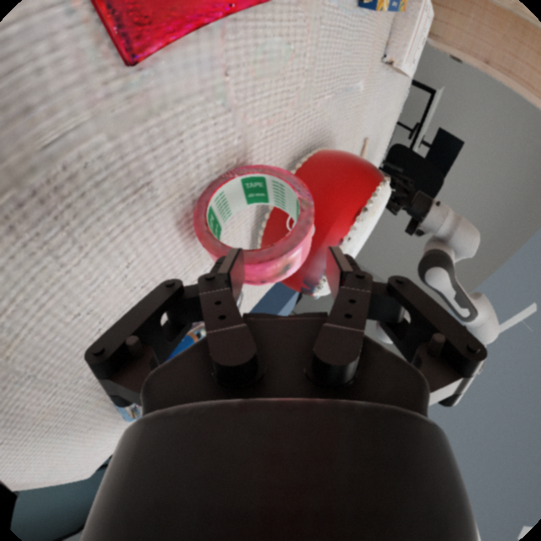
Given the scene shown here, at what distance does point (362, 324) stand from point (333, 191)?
0.245 meters

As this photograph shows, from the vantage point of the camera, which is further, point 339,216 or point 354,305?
point 339,216

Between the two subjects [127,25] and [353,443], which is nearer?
[353,443]

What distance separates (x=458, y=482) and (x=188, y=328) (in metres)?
0.117

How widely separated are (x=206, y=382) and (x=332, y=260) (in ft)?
0.317

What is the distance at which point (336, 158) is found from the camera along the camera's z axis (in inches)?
12.05

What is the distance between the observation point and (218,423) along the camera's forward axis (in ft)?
0.085

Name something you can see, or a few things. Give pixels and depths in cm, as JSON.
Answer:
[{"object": "red tape roll", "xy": [270, 185], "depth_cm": 23.3}]

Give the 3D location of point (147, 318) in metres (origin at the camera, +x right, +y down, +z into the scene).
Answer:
(-0.046, 0.018, 0.087)

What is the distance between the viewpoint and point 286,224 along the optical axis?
300mm

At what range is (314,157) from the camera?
0.317 meters

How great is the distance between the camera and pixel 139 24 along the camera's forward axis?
7.2cm

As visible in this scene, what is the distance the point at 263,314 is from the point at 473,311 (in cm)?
71.6

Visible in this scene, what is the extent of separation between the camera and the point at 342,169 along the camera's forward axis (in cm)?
29.3

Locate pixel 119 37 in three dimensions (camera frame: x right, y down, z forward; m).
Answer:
(-0.075, -0.115, 0.071)

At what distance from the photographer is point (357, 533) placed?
0.013m

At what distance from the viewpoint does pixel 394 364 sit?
63 mm
